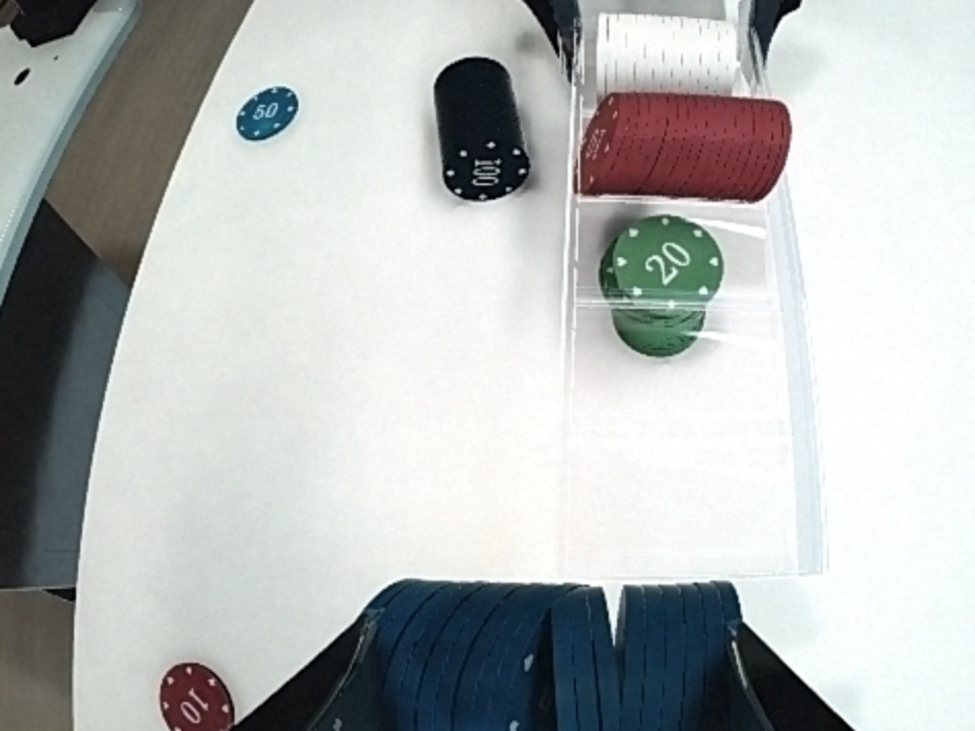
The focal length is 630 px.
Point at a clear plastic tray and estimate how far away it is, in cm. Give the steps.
Location: (706, 491)
Edge pixels: (561, 298), (807, 306)
Apparent size = √((807 - 561)² + (306 - 298)²) = 246 px
Real size ≈ 7.3 cm
Depth = focal length · real size / apparent size = 630 · 7.3 / 246 = 18.7 cm
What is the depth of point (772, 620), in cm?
21.6
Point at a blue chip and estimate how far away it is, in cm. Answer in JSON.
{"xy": [272, 116], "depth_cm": 30.1}
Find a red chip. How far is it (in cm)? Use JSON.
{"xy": [206, 707], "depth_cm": 19.6}
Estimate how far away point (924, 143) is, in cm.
29.9
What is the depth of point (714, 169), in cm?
19.2
